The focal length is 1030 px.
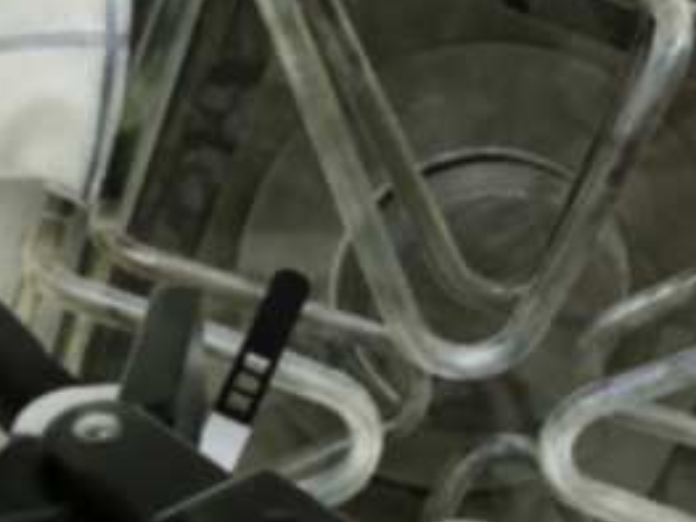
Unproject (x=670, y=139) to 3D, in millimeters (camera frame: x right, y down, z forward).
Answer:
(95, -36, 305)

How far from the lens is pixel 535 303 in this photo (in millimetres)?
219

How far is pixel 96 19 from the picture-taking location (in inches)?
8.41

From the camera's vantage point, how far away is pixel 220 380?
1.061ft

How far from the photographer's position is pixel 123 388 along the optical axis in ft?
0.406

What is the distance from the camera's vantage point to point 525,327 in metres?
0.221

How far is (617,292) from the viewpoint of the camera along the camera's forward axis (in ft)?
0.964

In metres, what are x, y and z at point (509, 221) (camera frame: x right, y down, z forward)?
(0.044, -0.011, 0.282)

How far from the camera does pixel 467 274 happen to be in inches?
9.96

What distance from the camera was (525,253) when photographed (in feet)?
0.936

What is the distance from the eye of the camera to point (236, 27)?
0.905 ft
